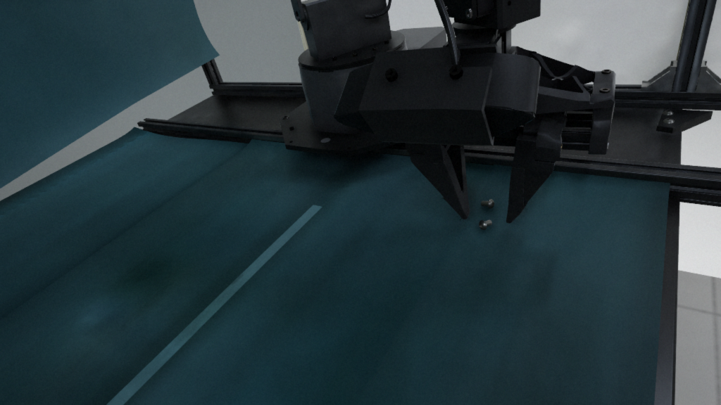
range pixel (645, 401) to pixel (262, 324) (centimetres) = 23.6
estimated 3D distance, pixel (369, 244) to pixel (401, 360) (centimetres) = 11.9
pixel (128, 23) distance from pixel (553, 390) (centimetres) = 74.1
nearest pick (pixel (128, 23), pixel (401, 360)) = pixel (401, 360)
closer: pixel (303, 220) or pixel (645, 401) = pixel (645, 401)
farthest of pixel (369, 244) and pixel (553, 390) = pixel (369, 244)
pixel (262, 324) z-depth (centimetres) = 31.3
